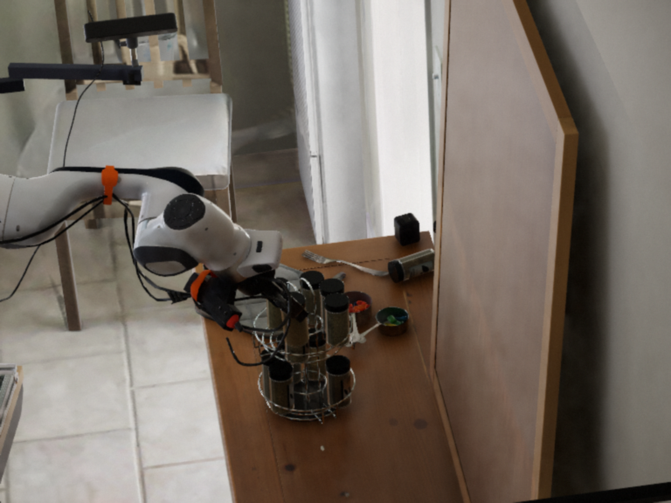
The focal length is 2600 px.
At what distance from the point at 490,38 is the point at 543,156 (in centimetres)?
40.5

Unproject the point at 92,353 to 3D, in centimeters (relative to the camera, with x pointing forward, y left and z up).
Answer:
(639.2, 59.9, -25.0)

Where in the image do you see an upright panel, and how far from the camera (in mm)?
(493, 447), 4194 mm

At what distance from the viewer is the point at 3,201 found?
4.270m

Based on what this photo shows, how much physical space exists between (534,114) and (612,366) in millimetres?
372

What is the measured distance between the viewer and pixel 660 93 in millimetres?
3132

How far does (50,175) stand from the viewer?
4323 mm

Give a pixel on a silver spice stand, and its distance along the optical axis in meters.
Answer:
(307, 391), 4.718 meters

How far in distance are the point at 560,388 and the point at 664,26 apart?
1147mm

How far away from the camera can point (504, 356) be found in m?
4.039

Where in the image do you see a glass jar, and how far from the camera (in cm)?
(414,269), 505.2 cm

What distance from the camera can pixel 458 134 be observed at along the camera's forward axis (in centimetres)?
435.2

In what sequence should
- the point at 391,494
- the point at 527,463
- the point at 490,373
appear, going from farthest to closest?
the point at 391,494, the point at 490,373, the point at 527,463

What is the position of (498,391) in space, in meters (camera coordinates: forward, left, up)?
(4.113, -0.258, -0.222)

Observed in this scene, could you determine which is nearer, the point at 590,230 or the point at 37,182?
the point at 590,230

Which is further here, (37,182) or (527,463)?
(37,182)

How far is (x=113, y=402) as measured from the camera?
20.428 feet

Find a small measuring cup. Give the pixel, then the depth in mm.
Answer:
(390, 332), 4914 mm

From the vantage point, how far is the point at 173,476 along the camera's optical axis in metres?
5.986

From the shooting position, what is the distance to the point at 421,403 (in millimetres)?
4751

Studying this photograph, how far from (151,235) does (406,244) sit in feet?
3.233
